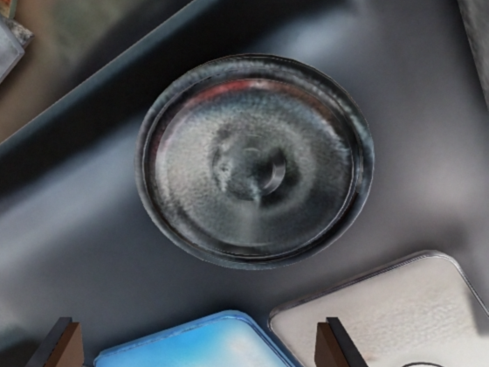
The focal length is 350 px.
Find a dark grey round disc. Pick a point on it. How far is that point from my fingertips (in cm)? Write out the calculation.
Where the fingertips would meet: pixel (199, 340), depth ≈ 11.3 cm
Dark grey round disc: pixel (252, 176), depth ≈ 8.7 cm
Forward = object depth - fingertip depth = 8.7 - 11.3 = -2.6 cm
Right of the fingertips ≈ 1.4 cm
Down from the fingertips ≈ -5.3 cm
Total distance = √(forward² + right² + down²) = √((-2.6)² + 1.4² + (-5.3)²) = 6.1 cm
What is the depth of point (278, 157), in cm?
8.6
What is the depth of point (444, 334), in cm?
13.2
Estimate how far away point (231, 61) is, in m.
0.072
